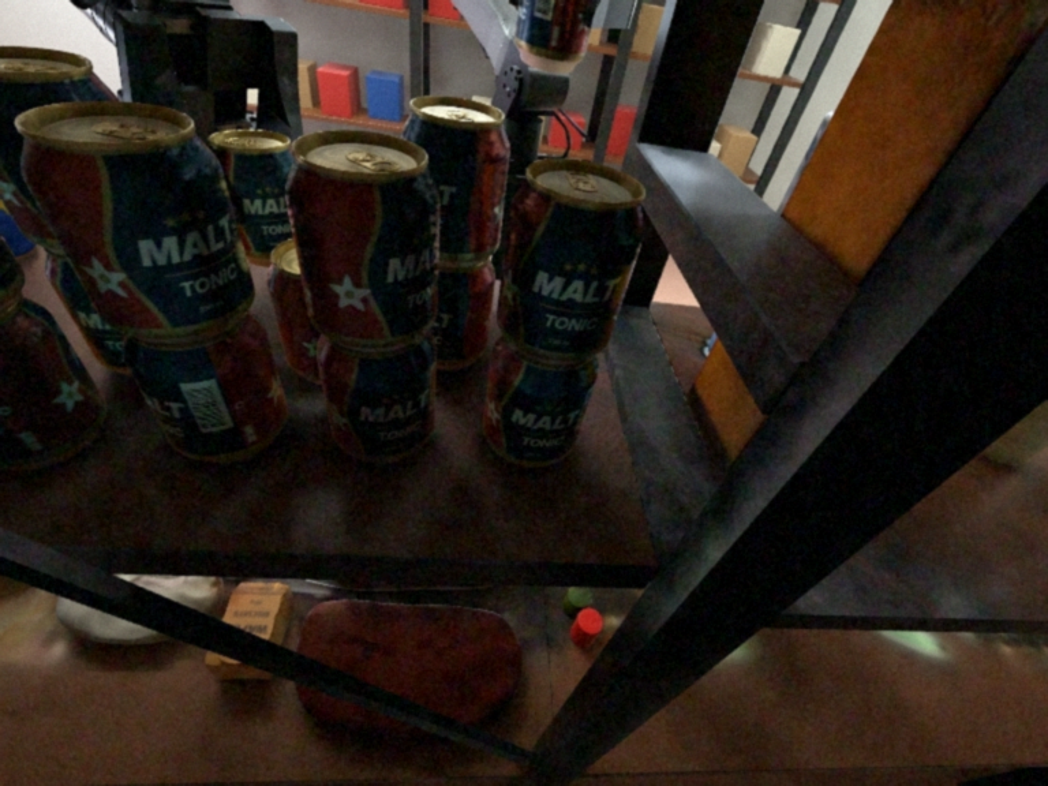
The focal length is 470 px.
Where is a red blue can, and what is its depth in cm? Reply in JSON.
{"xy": [542, 396], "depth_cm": 25.6}
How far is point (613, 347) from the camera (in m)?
0.423
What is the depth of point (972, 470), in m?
0.381
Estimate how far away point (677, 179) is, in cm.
31.8
